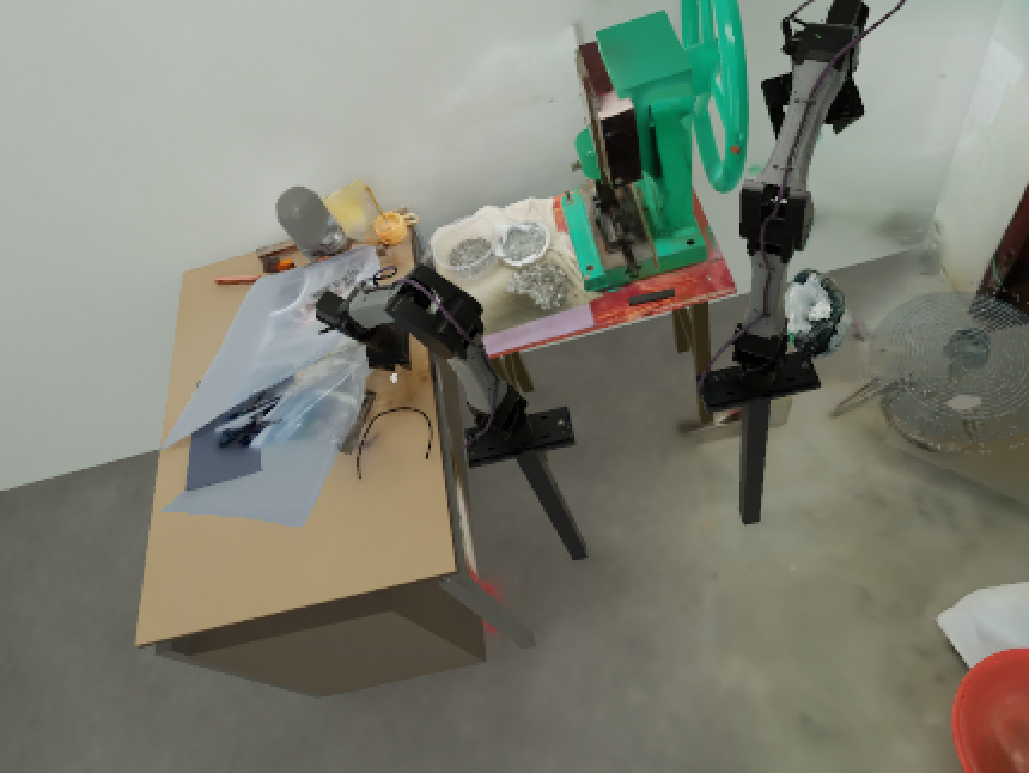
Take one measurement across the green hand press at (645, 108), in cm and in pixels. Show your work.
True span ≈ 28.6 cm
Edges: (581, 102), (748, 118)
Span in the image = √((748 - 581)² + (118 - 102)²) = 168 px
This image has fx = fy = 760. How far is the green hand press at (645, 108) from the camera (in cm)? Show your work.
Distance from the camera = focal length · true span / span in the image = 760 · 28.6 / 168 = 129.4 cm
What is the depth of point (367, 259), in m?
1.629
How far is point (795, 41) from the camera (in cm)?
106.7
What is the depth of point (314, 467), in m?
1.503
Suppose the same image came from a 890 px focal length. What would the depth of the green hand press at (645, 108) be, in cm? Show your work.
Distance from the camera = focal length · true span / span in the image = 890 · 28.6 / 168 = 151.5 cm
